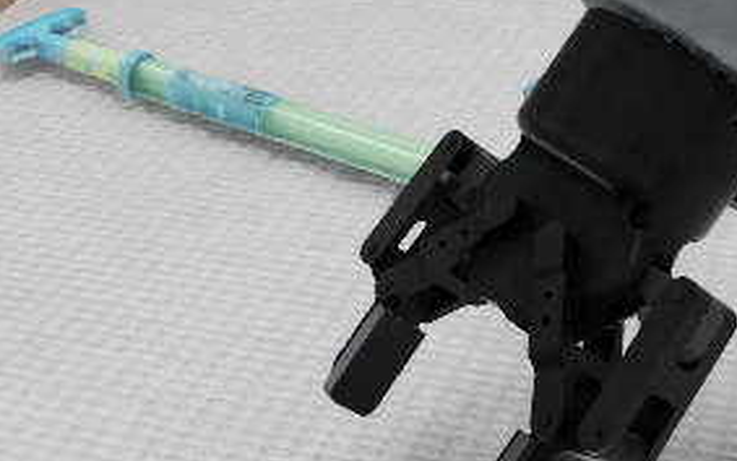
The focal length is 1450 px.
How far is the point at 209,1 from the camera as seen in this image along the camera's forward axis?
1057 millimetres

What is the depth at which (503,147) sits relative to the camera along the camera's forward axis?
82.2 cm

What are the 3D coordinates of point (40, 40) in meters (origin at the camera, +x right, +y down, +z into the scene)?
(-0.216, -0.125, 0.950)

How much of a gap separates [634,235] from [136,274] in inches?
13.27

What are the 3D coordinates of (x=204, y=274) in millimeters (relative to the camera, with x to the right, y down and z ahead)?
(-81, 22, 722)

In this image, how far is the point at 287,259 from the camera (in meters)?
0.730

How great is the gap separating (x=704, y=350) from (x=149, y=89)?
20.41 inches

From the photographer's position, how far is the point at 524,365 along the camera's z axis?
2.092 ft

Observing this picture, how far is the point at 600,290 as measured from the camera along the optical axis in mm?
455

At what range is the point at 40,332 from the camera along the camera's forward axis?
0.685 m

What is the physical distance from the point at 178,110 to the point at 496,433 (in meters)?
0.374

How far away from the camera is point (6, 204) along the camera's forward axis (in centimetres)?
80.0

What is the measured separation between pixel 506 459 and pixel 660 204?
92mm

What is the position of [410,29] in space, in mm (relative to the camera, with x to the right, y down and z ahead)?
(28, -137, 984)

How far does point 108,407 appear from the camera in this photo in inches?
24.80

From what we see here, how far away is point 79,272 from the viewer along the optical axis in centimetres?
73.1
